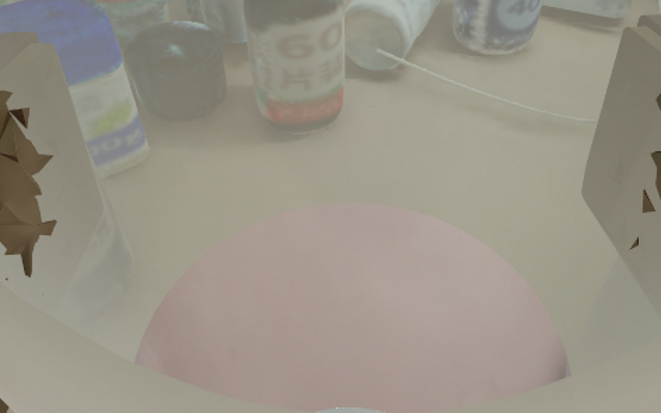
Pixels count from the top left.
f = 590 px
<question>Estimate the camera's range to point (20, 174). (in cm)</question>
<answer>5.5 centimeters.</answer>
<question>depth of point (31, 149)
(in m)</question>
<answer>0.057 meters.</answer>
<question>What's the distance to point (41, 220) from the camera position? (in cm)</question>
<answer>5.9 centimeters.</answer>
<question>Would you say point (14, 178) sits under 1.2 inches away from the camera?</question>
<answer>Nope.</answer>
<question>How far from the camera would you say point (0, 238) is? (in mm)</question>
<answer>52 millimeters.</answer>
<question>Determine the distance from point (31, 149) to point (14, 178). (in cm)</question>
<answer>0.4 centimeters.</answer>
